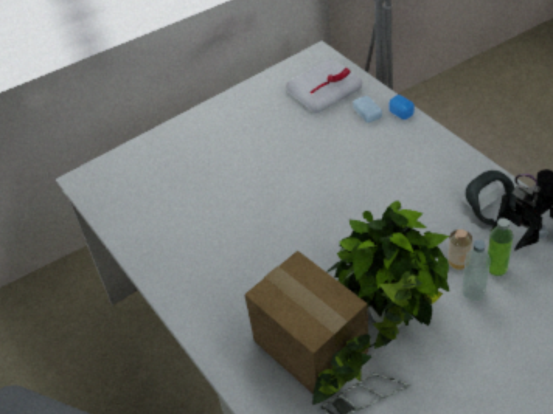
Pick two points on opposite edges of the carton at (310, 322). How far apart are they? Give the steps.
True size: about 27.6 cm
Opposite edges: (262, 279), (341, 350)
Size in pixels = sqrt((341 - 262)^2 + (350 - 279)^2) = 106 px
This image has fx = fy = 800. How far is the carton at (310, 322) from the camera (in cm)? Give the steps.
Distance from the camera = focal length * true size / size in pixels = 800 * 27.6 / 106 = 208.3 cm
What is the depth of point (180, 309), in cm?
236.1
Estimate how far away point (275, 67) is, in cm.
318.3
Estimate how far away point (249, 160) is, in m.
2.803
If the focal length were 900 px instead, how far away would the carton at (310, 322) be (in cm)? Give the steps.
Distance from the camera = focal length * true size / size in pixels = 900 * 27.6 / 106 = 234.3 cm
